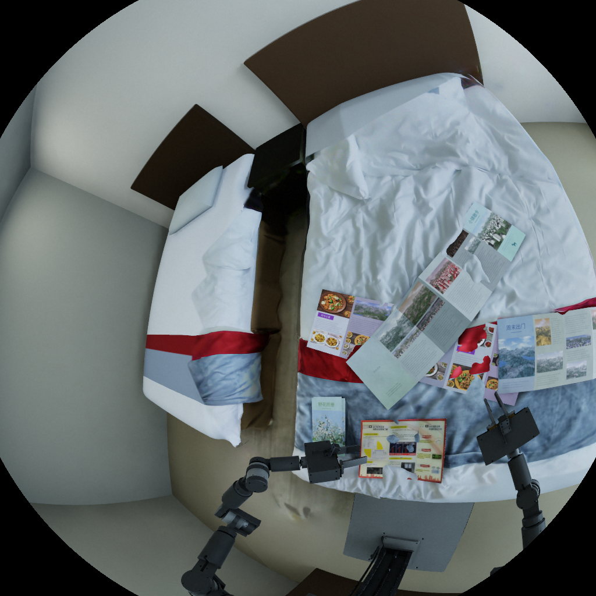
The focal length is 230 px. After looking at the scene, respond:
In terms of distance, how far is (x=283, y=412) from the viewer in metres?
1.465

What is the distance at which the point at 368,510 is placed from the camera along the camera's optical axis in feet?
2.310

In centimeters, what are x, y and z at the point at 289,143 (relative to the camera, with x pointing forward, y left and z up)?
(134.3, 5.7, 105.0)

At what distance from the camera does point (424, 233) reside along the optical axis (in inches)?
28.32

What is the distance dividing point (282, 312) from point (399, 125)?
138.9cm

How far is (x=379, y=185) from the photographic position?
855 millimetres

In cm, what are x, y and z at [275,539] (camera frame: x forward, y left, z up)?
(116.2, 18.8, -197.2)

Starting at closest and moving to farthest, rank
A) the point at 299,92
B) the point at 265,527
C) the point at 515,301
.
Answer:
the point at 515,301
the point at 299,92
the point at 265,527

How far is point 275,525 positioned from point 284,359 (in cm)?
142.0

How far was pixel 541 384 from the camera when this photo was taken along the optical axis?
0.367 meters

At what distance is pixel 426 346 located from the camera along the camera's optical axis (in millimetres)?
627

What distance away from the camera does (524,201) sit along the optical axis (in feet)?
1.607

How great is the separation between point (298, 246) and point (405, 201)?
1076mm

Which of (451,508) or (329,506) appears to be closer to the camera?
(451,508)

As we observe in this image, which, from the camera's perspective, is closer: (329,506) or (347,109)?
(347,109)

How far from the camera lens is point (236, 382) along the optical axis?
121.9 centimetres

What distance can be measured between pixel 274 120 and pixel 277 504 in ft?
9.330
